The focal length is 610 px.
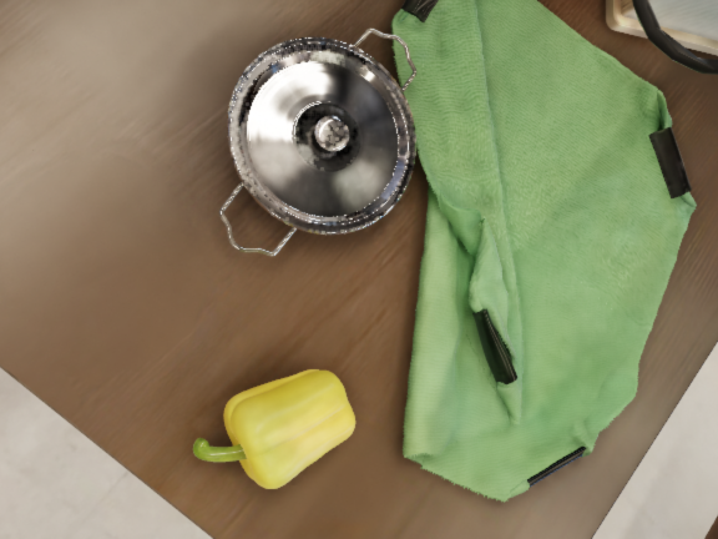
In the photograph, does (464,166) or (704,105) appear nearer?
(464,166)

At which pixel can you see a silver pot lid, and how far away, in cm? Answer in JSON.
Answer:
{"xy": [323, 162], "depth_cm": 30.9}

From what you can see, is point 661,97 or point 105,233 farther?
point 661,97

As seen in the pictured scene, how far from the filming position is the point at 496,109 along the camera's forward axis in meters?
0.38

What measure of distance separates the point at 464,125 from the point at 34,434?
2.783ft

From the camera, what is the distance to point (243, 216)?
1.073ft

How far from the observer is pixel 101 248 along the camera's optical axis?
0.30 meters

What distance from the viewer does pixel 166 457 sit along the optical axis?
309 mm

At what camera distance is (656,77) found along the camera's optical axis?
42.7 centimetres

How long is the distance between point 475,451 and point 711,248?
0.777ft

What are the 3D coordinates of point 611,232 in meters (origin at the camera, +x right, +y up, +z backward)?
(0.169, 0.025, -0.401)

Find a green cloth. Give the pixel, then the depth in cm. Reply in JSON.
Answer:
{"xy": [496, 363], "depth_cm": 35.5}

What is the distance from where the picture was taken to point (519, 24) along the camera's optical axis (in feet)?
1.27

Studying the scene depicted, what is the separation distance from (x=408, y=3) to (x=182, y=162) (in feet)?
0.53

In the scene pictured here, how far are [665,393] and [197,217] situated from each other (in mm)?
331

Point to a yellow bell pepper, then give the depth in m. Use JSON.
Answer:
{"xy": [284, 446], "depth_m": 0.287}

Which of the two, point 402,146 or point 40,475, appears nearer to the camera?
point 402,146

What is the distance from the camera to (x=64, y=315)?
0.975ft

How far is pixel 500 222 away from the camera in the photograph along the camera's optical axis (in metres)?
0.37

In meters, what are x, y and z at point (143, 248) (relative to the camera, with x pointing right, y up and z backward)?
(-0.107, 0.010, -0.310)
